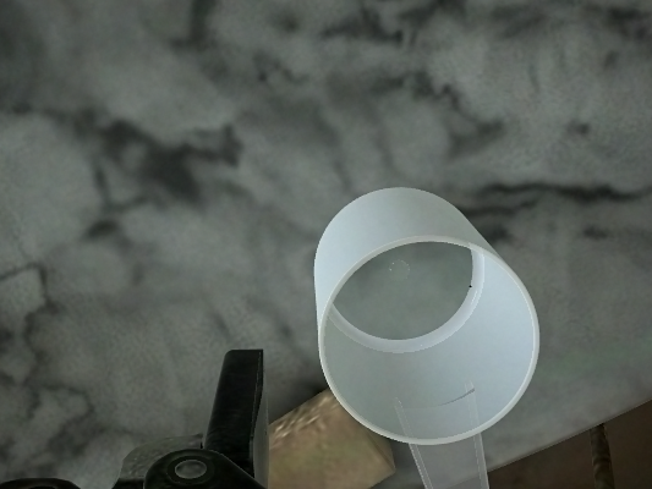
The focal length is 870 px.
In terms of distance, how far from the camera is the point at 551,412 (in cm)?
24.2

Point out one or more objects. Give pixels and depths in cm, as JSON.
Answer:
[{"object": "white plastic scoop", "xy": [461, 356], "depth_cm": 21.9}]

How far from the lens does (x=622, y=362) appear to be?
0.784 ft

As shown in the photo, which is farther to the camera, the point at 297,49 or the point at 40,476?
the point at 40,476

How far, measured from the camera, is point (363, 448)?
0.741ft

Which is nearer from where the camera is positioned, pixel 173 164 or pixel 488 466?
pixel 173 164

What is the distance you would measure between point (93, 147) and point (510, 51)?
10.6 cm

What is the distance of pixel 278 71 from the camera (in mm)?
212

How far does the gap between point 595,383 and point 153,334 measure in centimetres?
12.2

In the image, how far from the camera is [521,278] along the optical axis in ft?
0.755

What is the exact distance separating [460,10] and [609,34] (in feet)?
0.123

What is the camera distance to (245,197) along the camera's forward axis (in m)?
0.221

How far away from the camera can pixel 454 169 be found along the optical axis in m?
0.221

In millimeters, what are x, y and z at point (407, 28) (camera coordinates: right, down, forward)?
(20, -52, 210)

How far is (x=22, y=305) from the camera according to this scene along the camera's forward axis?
8.91 inches

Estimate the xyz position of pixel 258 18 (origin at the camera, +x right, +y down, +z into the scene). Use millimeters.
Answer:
(-16, -54, 208)

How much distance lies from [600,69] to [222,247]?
0.344 ft
